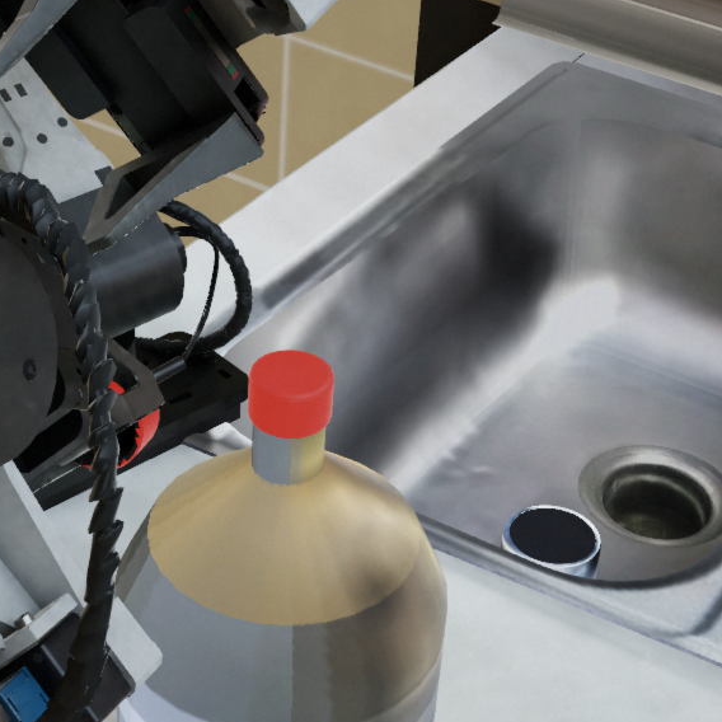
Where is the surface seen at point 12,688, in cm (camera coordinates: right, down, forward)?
(-9.5, 8.9, 51.6)

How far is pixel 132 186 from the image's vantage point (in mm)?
757

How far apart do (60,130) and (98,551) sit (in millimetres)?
588

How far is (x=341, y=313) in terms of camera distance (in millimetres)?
1263

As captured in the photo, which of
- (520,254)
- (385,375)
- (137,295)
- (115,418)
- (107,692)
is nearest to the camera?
(107,692)

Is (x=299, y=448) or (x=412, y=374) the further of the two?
(x=412, y=374)

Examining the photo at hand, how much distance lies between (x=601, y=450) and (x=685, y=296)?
14.3cm

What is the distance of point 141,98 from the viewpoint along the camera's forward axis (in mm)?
754

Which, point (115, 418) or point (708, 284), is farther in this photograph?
point (708, 284)

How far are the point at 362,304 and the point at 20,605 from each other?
0.755m

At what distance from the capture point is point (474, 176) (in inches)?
53.67

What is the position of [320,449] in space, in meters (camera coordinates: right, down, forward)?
(-0.015, 0.034, 0.727)

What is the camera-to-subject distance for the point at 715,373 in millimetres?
1477

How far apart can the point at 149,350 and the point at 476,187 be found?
343mm

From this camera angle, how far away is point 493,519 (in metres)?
1.350

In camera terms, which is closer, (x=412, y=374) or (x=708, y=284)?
(x=412, y=374)

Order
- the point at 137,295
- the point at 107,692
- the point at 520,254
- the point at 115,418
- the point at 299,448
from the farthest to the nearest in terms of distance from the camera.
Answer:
the point at 520,254 > the point at 137,295 > the point at 299,448 > the point at 115,418 > the point at 107,692

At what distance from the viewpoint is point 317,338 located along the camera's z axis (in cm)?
124.7

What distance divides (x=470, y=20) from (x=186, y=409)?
0.645m

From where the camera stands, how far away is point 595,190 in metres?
1.465

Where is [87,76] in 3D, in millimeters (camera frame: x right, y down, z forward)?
(-107, -111, 748)

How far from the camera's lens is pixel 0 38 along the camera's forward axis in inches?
26.89

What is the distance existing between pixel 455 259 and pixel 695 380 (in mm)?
239
